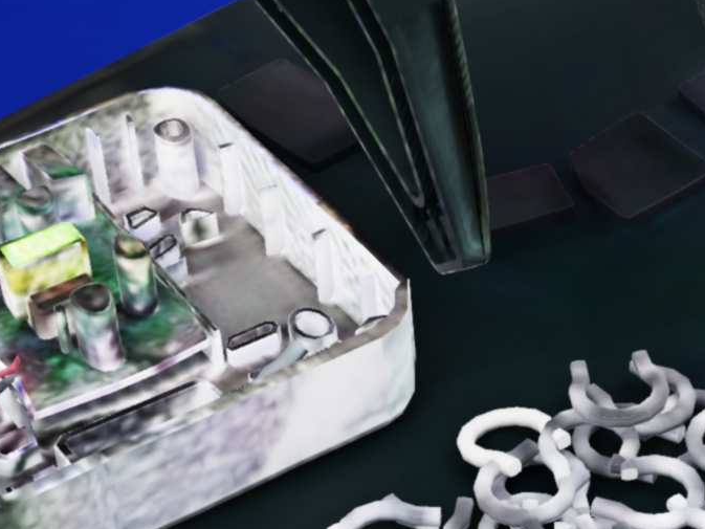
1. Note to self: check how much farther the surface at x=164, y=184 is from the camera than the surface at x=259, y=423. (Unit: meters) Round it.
0.08
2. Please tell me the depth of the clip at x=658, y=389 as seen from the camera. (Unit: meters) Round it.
0.52
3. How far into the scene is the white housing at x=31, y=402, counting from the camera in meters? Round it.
0.53
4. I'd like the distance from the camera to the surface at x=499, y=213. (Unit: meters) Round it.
0.58
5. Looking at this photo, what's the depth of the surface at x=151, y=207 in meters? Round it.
0.59
